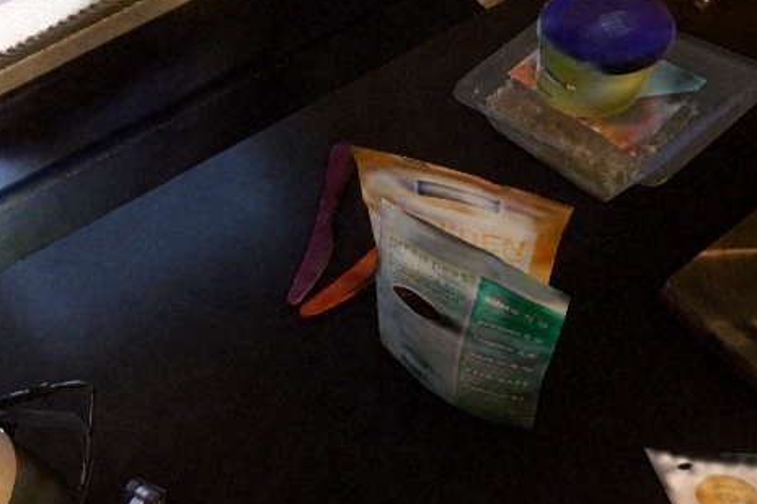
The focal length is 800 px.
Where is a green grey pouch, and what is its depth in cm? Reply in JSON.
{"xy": [462, 348], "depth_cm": 53.3}
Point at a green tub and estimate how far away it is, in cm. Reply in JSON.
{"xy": [602, 28], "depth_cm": 60.8}
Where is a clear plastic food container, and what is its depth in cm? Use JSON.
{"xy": [682, 90], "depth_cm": 65.1}
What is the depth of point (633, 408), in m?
0.605
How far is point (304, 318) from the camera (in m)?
0.669
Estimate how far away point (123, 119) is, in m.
1.196
